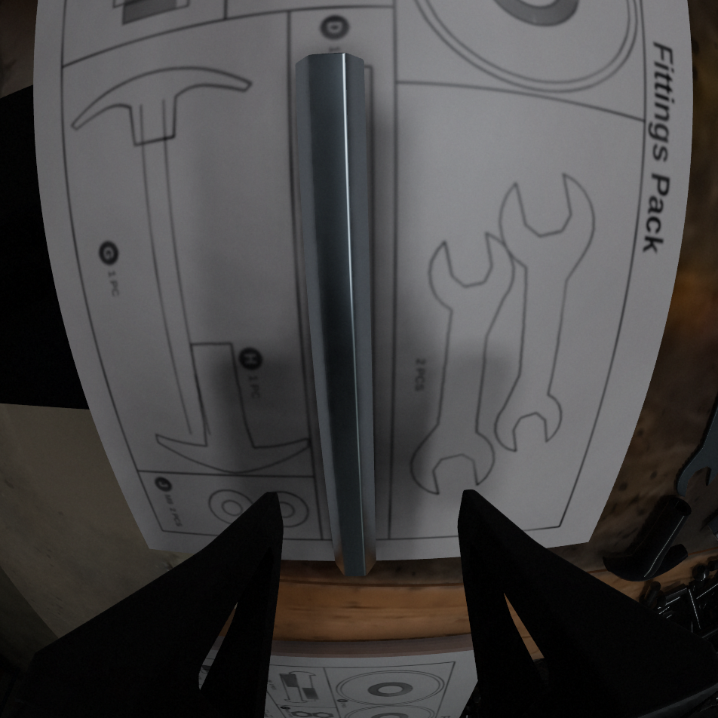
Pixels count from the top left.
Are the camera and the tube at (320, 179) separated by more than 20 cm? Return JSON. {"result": false}
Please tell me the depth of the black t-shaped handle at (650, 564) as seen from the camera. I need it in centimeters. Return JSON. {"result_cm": 17}
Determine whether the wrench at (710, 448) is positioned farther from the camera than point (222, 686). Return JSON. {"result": true}
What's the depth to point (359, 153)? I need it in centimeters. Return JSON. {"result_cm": 10}
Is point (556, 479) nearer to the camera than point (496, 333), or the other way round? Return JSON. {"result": "point (496, 333)"}
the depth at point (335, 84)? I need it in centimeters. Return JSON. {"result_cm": 9}
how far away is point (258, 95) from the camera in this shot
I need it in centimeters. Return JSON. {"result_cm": 10}
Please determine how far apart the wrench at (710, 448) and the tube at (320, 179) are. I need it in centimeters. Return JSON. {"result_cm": 21}
